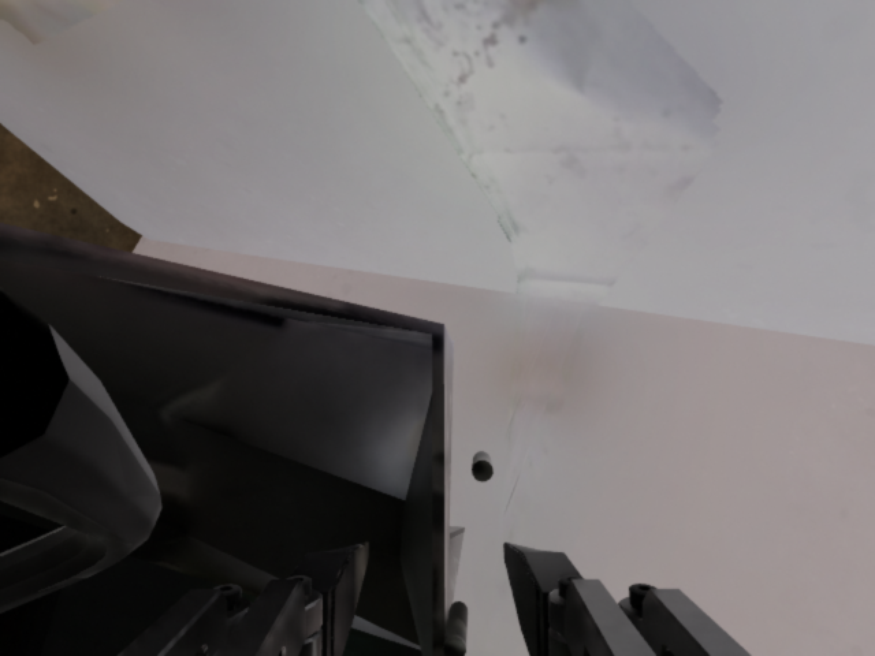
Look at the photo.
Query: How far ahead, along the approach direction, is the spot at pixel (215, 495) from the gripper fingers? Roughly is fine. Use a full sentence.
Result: In the gripper's forward direction, the gap from the tips to the spot at pixel (215, 495) measures 2 in.
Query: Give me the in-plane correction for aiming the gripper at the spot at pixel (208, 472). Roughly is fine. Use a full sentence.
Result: Lining the jaws up with the spot at pixel (208, 472) requires a translation of 4 in to the left and 1 in up.
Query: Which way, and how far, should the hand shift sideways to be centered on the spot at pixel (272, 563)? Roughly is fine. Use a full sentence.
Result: The left/right displacement of the spot at pixel (272, 563) relative to the tool tip is 3 in to the left.
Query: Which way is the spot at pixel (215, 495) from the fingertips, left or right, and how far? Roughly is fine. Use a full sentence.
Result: The lateral move that lines the hand up with the spot at pixel (215, 495) is 4 in to the left.
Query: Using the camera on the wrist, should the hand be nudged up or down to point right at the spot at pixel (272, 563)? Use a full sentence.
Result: To point right at the spot at pixel (272, 563), the image-frame shift for the gripper is down.
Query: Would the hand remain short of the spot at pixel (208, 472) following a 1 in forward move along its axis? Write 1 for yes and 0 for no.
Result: 1
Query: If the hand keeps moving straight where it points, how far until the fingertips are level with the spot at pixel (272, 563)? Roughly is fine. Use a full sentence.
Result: The spot at pixel (272, 563) lies ahead of the gripper tips, along the gripper axis, by 2 in.
